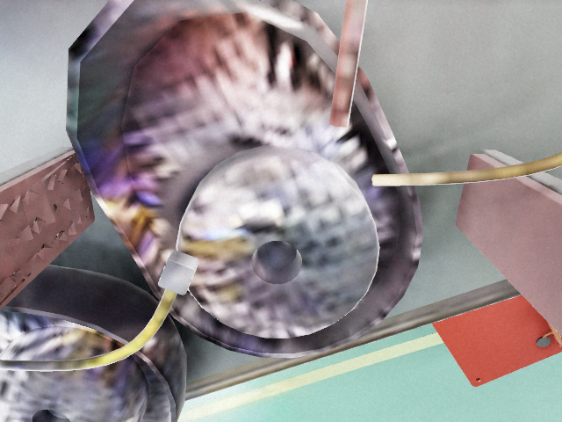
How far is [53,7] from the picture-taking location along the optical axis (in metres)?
0.10

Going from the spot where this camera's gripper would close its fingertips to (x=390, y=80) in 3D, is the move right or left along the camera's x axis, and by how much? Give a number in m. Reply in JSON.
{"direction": "right", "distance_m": 0.031}

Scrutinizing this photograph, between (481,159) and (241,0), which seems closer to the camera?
(241,0)

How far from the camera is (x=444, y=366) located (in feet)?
3.91

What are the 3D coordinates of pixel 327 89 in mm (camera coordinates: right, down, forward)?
(10, -26, 81)

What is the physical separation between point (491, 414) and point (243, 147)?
154.1 centimetres

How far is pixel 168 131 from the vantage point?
8.5cm

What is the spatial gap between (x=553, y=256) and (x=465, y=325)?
845 mm

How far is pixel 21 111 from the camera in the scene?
0.11m

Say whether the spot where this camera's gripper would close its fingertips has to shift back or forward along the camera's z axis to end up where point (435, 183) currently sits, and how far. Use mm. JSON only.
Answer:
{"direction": "back", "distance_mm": 30}

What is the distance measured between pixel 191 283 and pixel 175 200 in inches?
0.82

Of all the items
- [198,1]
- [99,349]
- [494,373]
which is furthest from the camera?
[494,373]

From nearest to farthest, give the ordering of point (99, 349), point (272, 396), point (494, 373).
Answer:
1. point (99, 349)
2. point (494, 373)
3. point (272, 396)

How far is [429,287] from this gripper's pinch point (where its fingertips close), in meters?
0.07

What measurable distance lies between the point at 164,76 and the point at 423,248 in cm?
9.4

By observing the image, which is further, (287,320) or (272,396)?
(272,396)

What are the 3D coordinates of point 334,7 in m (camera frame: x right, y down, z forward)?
(0.014, -0.052, 0.098)

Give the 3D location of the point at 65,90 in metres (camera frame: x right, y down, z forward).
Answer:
(-0.061, -0.034, 0.105)

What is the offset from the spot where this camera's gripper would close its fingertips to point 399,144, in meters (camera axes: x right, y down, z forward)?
(0.036, -0.014, 0.015)

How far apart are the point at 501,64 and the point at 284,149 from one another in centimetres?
6.7

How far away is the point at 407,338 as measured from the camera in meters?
1.15

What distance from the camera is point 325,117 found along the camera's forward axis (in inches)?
3.28

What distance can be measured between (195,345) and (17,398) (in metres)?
0.06

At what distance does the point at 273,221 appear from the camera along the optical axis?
0.255ft

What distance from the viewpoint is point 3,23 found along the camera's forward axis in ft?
0.32

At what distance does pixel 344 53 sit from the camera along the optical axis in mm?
61

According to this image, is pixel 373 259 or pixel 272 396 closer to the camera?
pixel 373 259
